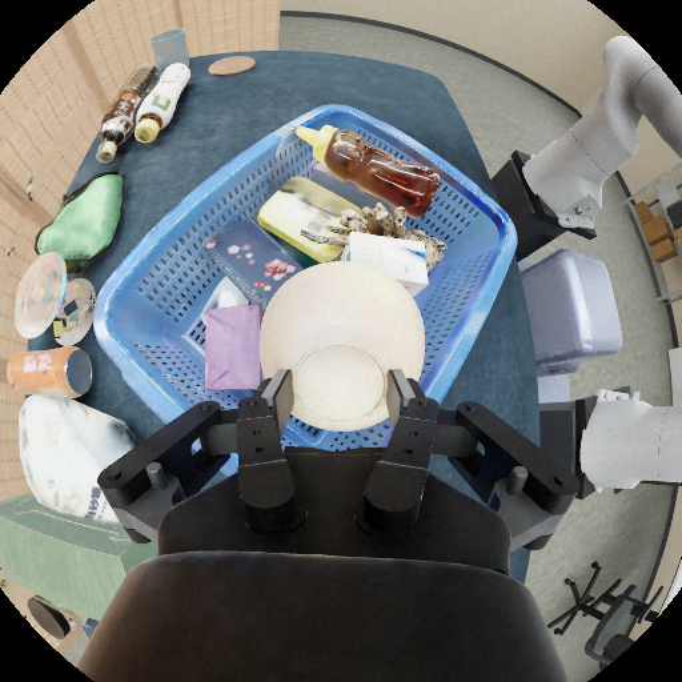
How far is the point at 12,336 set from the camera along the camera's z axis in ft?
1.51

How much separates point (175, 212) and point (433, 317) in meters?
0.26

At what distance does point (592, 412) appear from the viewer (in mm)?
337

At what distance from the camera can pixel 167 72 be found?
0.952 feet

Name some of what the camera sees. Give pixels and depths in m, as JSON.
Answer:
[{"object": "orange can", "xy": [53, 369], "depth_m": 0.192}, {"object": "beige bowl", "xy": [335, 381], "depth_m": 0.153}, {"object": "honey bottle", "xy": [405, 176], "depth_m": 0.227}]

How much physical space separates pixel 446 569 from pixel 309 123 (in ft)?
1.10

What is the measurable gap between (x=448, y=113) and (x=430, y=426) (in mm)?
646

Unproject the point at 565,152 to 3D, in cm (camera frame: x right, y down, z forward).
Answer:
(39.0, -32.8, 32.0)

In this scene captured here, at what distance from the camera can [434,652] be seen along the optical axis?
0.01 meters

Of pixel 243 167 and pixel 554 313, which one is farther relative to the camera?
pixel 554 313

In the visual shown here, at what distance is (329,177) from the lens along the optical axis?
0.928 ft

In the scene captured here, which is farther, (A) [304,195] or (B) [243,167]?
(A) [304,195]

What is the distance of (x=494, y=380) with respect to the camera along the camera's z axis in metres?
0.33

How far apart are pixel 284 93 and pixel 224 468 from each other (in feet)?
1.86

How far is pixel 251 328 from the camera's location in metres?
0.23

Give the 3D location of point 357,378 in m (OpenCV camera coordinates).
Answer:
(0.009, 0.020, 0.152)

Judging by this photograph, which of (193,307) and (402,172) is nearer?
(402,172)

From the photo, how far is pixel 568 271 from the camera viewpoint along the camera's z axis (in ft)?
1.31
